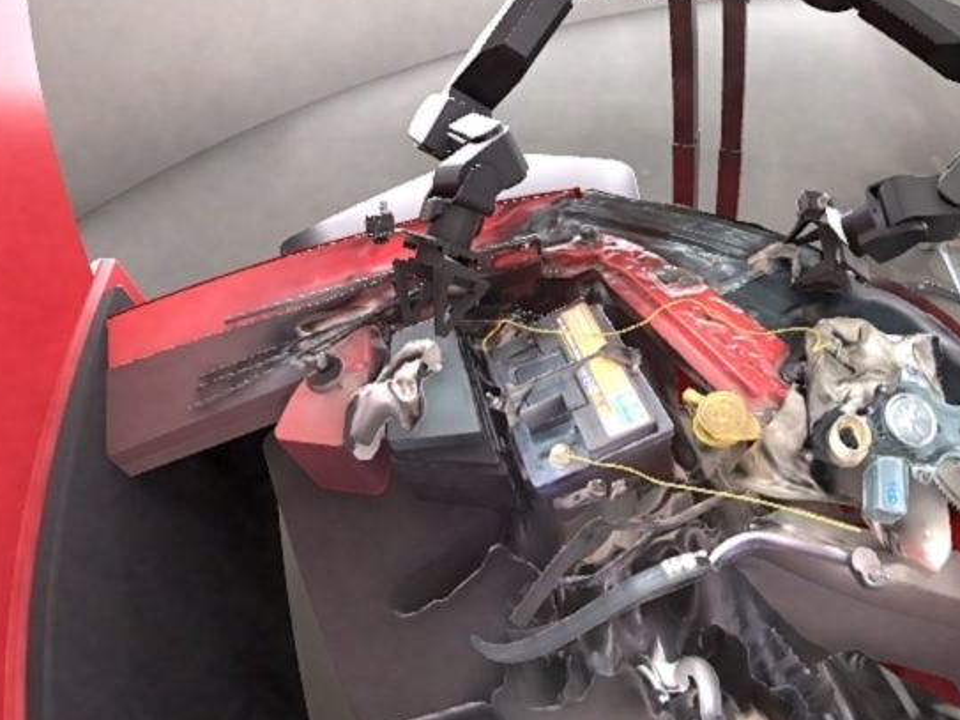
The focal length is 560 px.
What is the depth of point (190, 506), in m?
0.866
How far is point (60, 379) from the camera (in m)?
0.686
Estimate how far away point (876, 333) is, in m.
0.572
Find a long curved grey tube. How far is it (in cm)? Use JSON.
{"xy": [531, 597], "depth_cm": 55.1}
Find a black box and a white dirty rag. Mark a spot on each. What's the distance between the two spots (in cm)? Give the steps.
Black box: at (495, 480), depth ≈ 62.8 cm
White dirty rag: at (363, 411), depth ≈ 60.1 cm
Gap in the image plane ≈ 16.6 cm
Depth gap = 62.8 - 60.1 = 2.7 cm
Straight-line distance = sqrt(gap in the image plane^2 + depth gap^2) = sqrt(16.6^2 + 2.7^2) = 16.8 cm
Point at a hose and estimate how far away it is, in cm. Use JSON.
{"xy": [633, 593], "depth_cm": 51.8}
